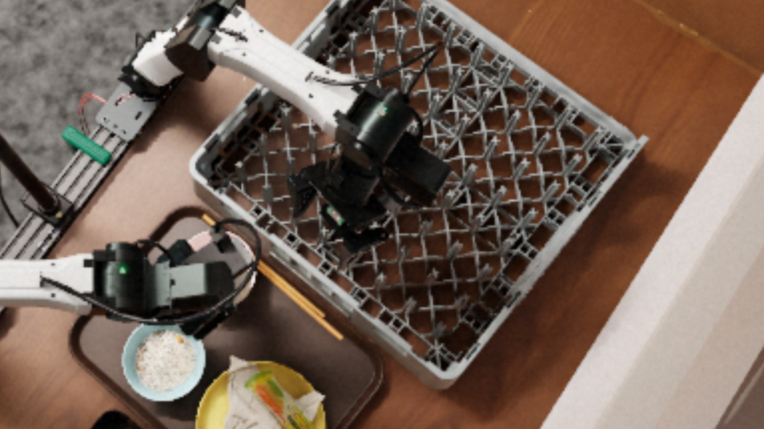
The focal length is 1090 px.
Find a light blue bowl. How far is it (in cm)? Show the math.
Pixel: (172, 396)
Edges: (124, 363), (204, 363)
Span in the image = 204 − 124 = 80 px
Physical span ≈ 11.8 cm
Distance from the camera = focal length × physical span / span in the image = 1090 × 11.8 / 80 = 160.8 cm
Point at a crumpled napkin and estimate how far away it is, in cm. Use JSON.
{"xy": [246, 424], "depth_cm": 157.5}
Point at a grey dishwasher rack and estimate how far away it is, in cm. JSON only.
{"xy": [391, 342], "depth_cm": 154.7}
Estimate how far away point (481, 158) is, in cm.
166.3
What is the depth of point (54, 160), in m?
2.525
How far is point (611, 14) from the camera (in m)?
1.732
